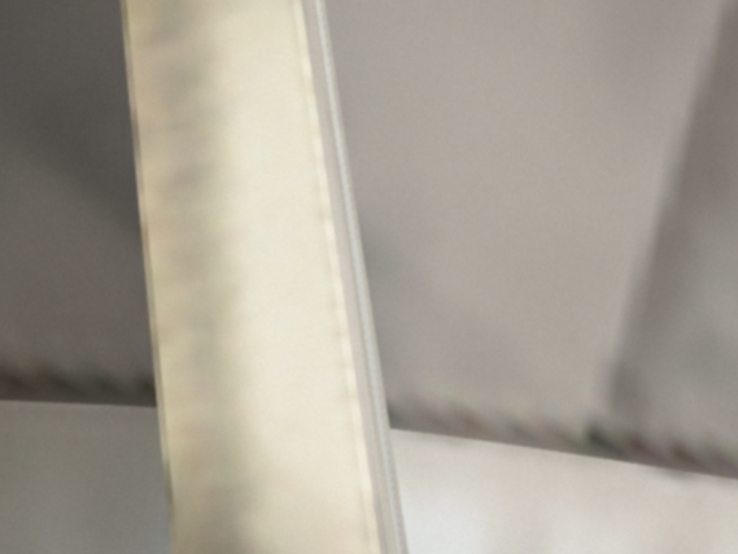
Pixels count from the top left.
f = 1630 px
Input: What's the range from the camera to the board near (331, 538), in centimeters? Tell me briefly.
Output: The board near (331, 538) is at a depth of 14 cm.
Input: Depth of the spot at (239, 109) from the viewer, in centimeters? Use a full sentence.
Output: The spot at (239, 109) appears at a camera distance of 15 cm.
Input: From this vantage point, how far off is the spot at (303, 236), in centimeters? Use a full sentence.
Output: Along the camera's viewing axis, the spot at (303, 236) is 15 cm out.
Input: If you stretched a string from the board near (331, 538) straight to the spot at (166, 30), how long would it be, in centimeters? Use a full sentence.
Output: The vector from the board near (331, 538) to the spot at (166, 30) has a length of 5 cm.
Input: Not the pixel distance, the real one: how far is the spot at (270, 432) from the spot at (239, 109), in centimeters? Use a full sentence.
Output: The segment joining the spot at (270, 432) and the spot at (239, 109) has a length of 3 cm.
